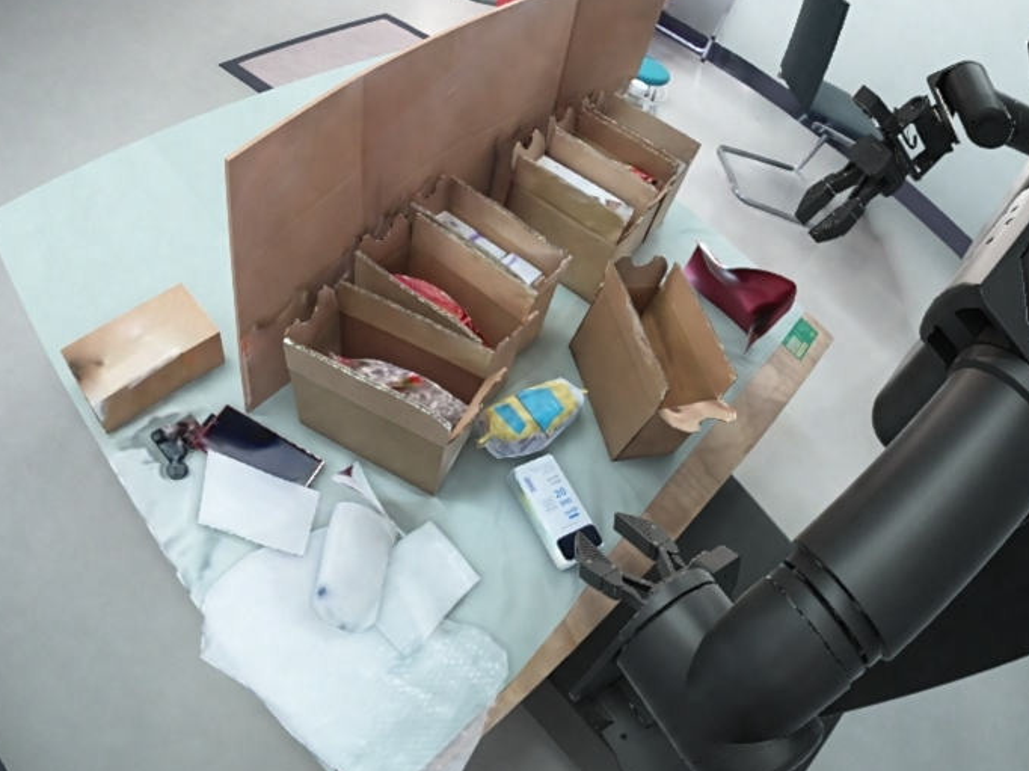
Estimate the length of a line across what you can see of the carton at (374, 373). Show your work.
True span ≈ 26.3 cm
Opposite edges: (288, 326), (472, 428)
Apparent span = sqrt((472 - 288)^2 + (428 - 326)^2) = 210 px
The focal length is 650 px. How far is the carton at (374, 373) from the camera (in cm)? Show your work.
Distance = focal length * true span / apparent span = 650 * 26.3 / 210 = 81.4 cm
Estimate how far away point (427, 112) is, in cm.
78.9
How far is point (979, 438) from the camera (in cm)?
23.0
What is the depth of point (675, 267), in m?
0.87
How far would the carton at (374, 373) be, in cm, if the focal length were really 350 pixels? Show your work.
Distance = focal length * true span / apparent span = 350 * 26.3 / 210 = 43.8 cm
